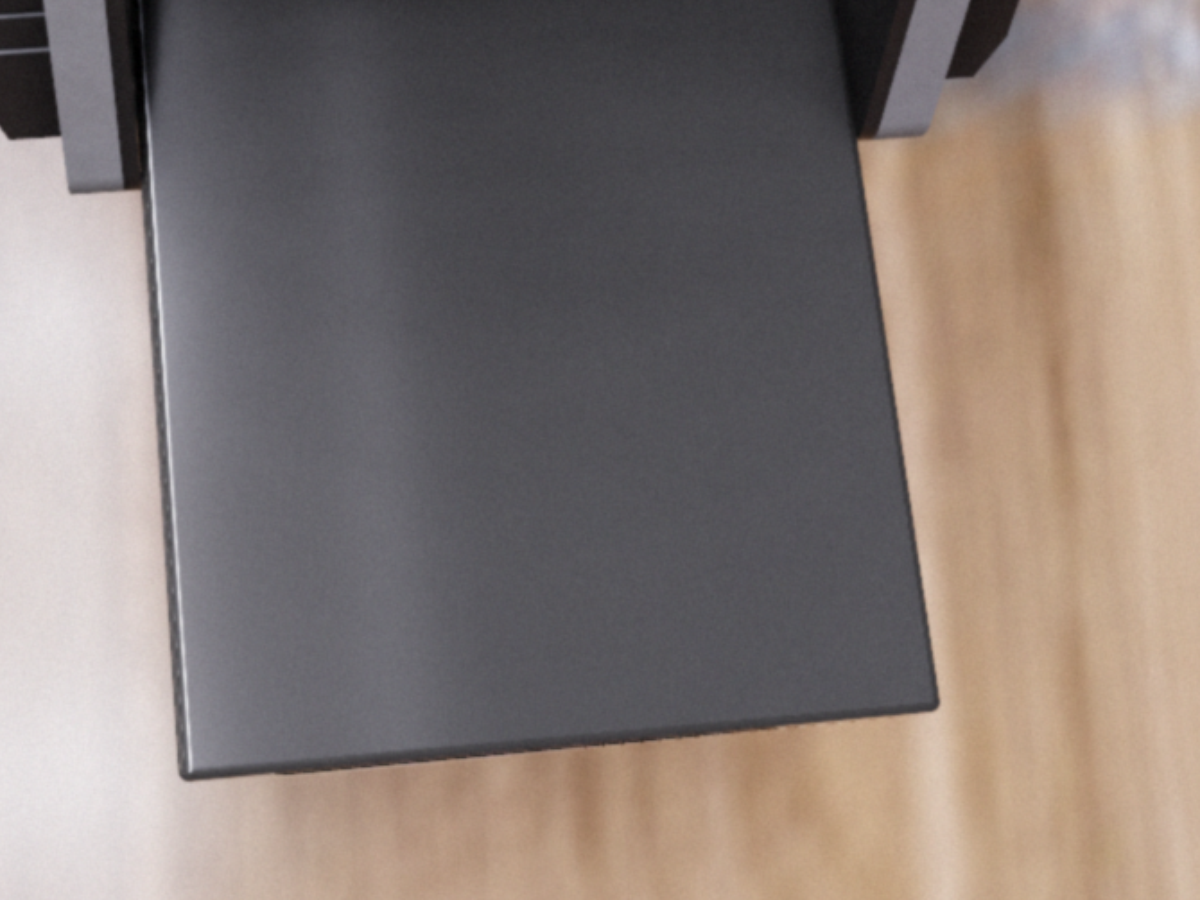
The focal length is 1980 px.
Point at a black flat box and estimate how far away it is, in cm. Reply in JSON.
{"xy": [390, 307], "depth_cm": 17.9}
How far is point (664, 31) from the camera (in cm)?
18.7
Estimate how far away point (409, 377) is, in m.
0.178
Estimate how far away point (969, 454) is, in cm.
27.8
